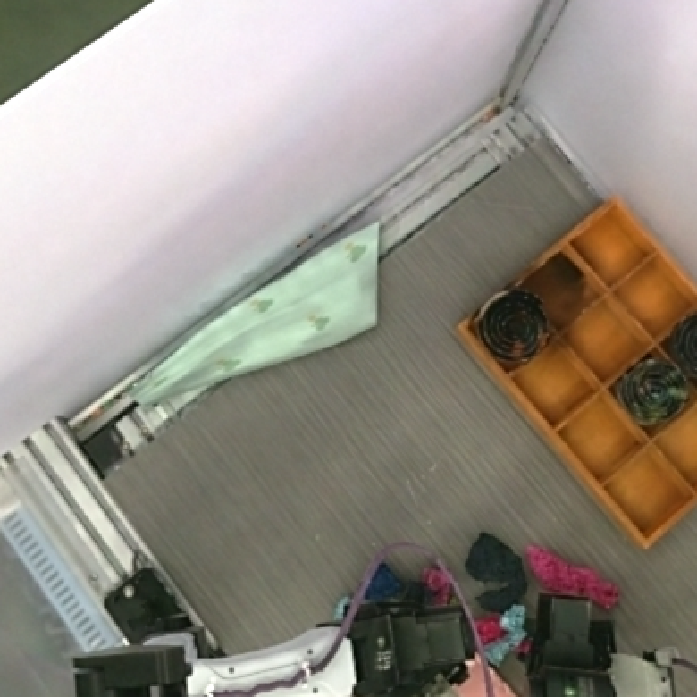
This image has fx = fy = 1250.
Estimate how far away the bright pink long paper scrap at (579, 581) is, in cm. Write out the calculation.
True span ~ 11.6 cm
Opposite edges: (529, 561), (618, 597)
Span in pixels = sqrt((618 - 529)**2 + (597 - 561)**2) = 96 px
Depth = focal length * true span / span in pixels = 1250 * 11.6 / 96 = 151.0 cm
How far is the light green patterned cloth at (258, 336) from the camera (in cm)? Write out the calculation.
True span ~ 33.8 cm
Opposite edges: (139, 401), (376, 272)
Span in pixels = sqrt((376 - 139)**2 + (401 - 272)**2) = 270 px
Depth = focal length * true span / span in pixels = 1250 * 33.8 / 270 = 156.5 cm
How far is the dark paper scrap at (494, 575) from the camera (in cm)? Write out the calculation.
True span ~ 8.0 cm
Opposite edges: (470, 551), (518, 599)
Span in pixels = sqrt((518 - 470)**2 + (599 - 551)**2) = 68 px
Depth = focal length * true span / span in pixels = 1250 * 8.0 / 68 = 147.1 cm
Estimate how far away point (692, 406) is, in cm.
153.4
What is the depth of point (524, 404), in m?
1.53
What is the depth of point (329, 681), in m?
1.16
